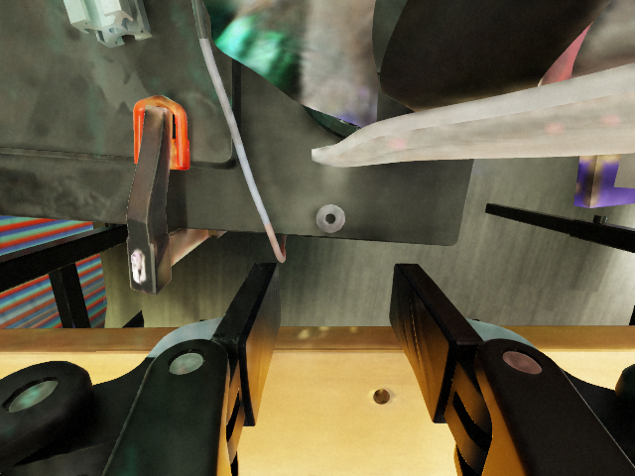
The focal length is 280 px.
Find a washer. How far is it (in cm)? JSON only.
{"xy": [329, 228], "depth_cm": 19.1}
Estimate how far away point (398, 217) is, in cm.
19.2
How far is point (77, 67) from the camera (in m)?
0.158
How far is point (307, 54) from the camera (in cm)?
6.4
